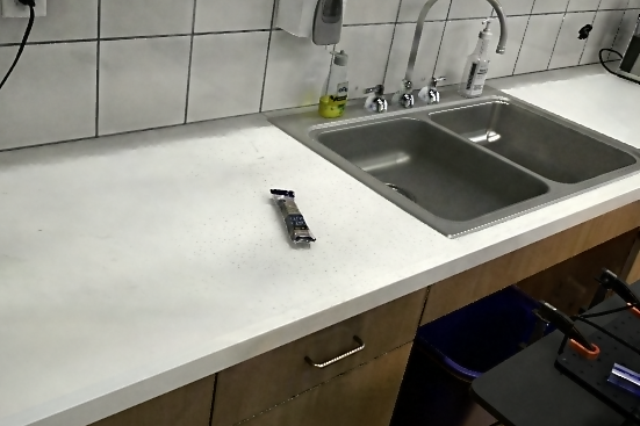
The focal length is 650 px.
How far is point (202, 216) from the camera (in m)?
1.095
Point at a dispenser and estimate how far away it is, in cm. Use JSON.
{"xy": [330, 14], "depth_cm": 139.2}
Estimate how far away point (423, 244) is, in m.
1.107
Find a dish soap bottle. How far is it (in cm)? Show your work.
Pixel: (332, 88)
Edge pixels: (329, 118), (340, 66)
Apparent span = sqrt((340 - 329)^2 + (118 - 66)^2) = 53 px
True span ≈ 12.6 cm
Distance = focal length * true span / apparent span = 650 * 12.6 / 53 = 154.5 cm
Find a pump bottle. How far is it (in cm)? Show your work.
Pixel: (479, 55)
Edge pixels: (467, 97), (484, 39)
Apparent span = sqrt((484 - 467)^2 + (97 - 39)^2) = 60 px
True span ≈ 16.5 cm
Distance = focal length * true span / apparent span = 650 * 16.5 / 60 = 178.8 cm
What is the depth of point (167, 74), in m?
1.346
